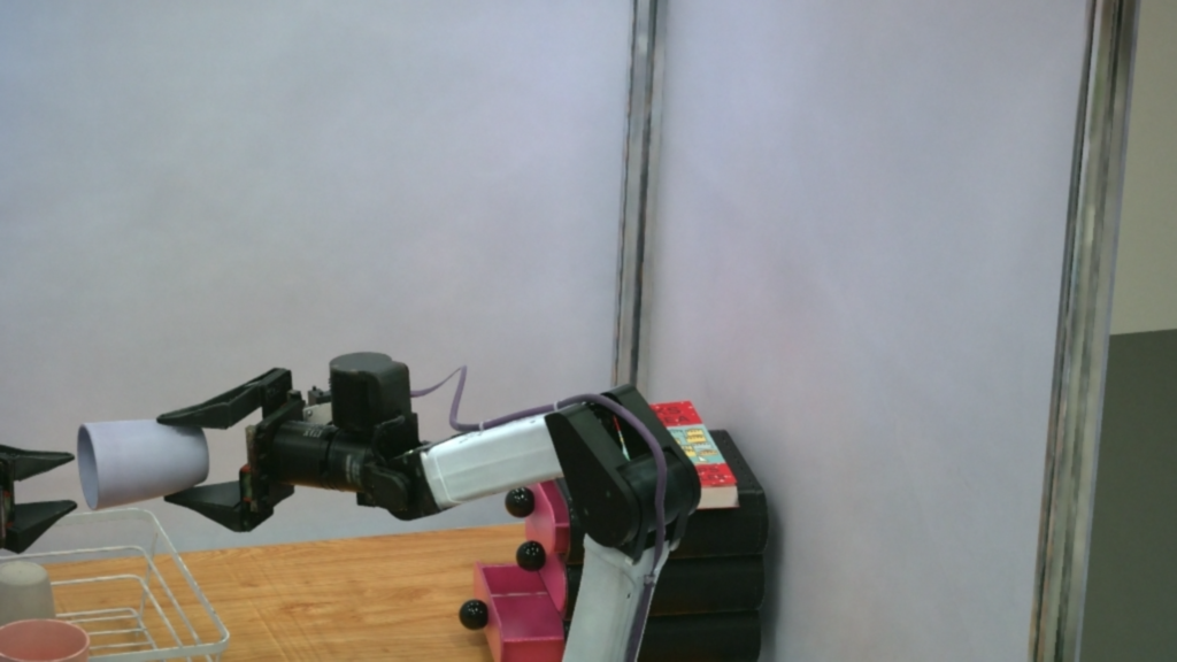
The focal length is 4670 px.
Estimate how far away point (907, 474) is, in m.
4.17
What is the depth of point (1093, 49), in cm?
364.9
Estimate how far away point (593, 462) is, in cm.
389.9
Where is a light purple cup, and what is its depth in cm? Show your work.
Location: (132, 477)
Endpoints: (78, 467), (208, 458)
Size in the image = sqrt((208 - 78)**2 + (467 - 458)**2) = 130 px
Real size ~ 12.4 cm
Depth = focal length * real size / size in the image = 4670 * 12.4 / 130 = 445.4 cm
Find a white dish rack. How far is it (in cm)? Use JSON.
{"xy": [107, 514], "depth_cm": 450.8}
